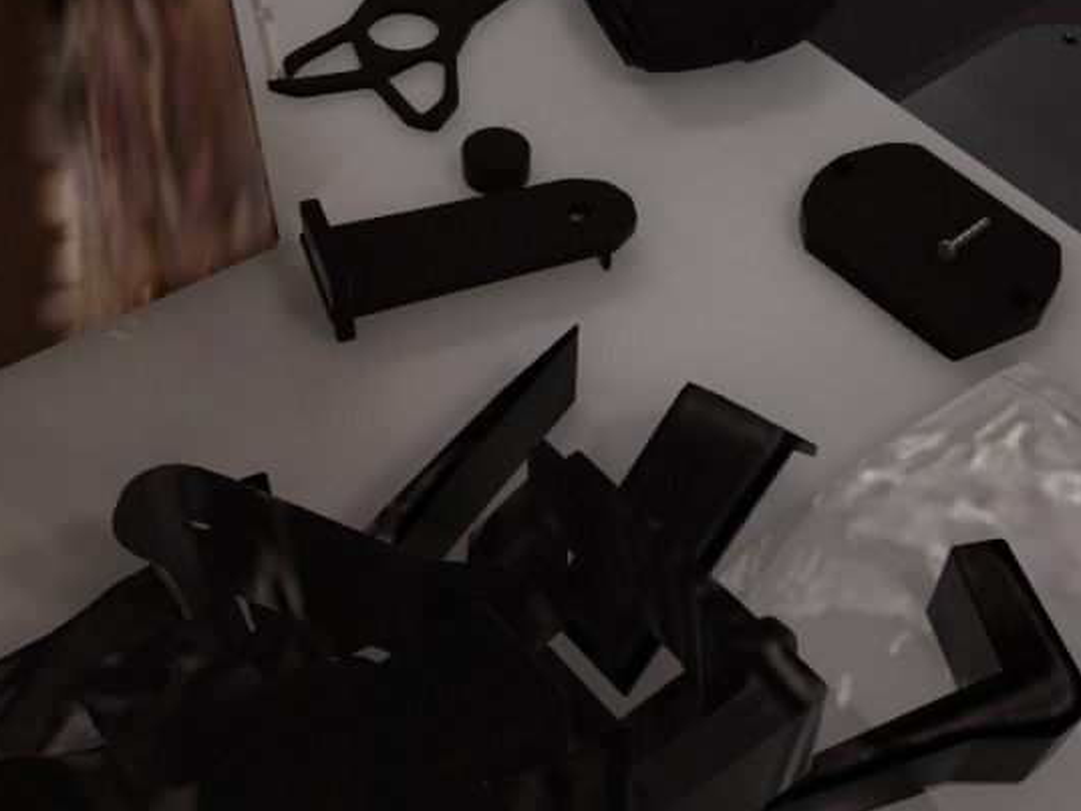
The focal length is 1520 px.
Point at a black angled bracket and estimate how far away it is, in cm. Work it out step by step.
Pixel: (373, 284)
Endpoints: (310, 272), (621, 247)
Size in the image = sqrt((621 - 310)^2 + (272 - 247)^2) = 312 px
Actual size: about 8.3 cm
Depth = focal length * actual size / size in the image = 1520 * 8.3 / 312 = 40.4 cm
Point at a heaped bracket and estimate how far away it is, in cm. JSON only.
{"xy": [780, 717], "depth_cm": 26.3}
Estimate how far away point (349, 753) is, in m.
0.276
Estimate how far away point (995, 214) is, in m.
0.448
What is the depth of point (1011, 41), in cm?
111.1
